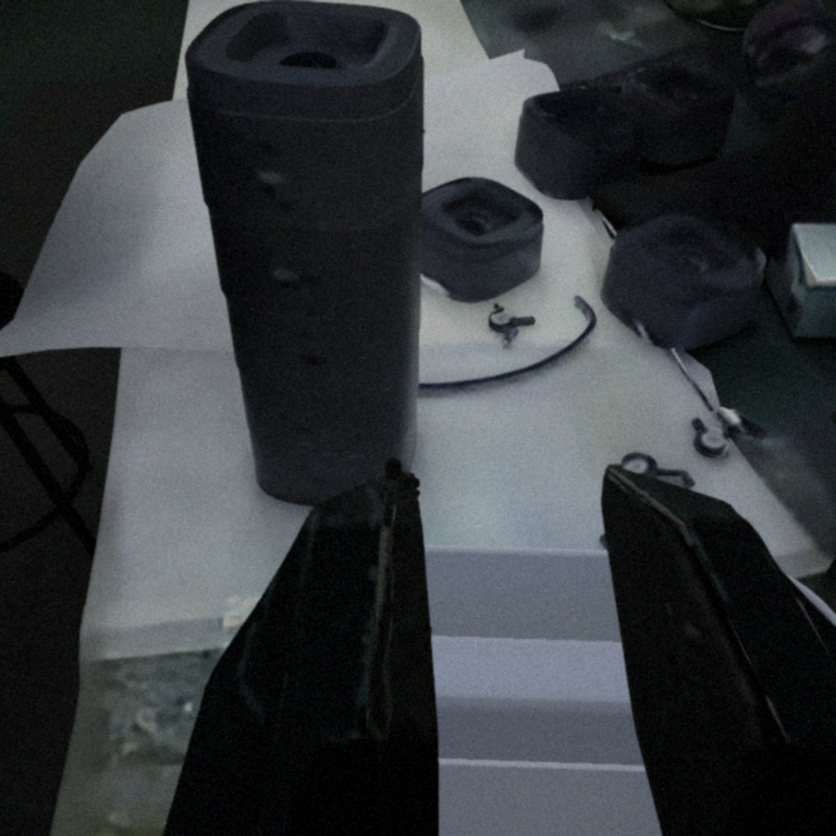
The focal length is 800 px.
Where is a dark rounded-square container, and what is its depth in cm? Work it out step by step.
Pixel: (269, 73)
Opposite edges: (190, 114), (423, 117)
Size in the image = √((423 - 190)² + (117 - 114)²) = 233 px
True size ≈ 8.0 cm
Distance = focal length × true size / size in the image = 800 × 8.0 / 233 = 27.5 cm
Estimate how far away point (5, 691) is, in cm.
111.3
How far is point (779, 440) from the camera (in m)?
0.440
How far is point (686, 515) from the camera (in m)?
0.077
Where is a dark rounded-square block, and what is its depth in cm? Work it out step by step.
Pixel: (569, 159)
Opposite edges: (517, 135), (642, 152)
Size in the image = √((642 - 517)² + (152 - 135)²) = 126 px
True size ≈ 9.6 cm
Distance = focal length × true size / size in the image = 800 × 9.6 / 126 = 61.0 cm
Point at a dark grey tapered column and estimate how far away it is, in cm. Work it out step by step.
Pixel: (357, 427)
Opposite edges: (247, 424), (417, 392)
Size in the image = √((417 - 247)² + (424 - 392)²) = 173 px
True size ≈ 8.1 cm
Distance = focal length × true size / size in the image = 800 × 8.1 / 173 = 37.5 cm
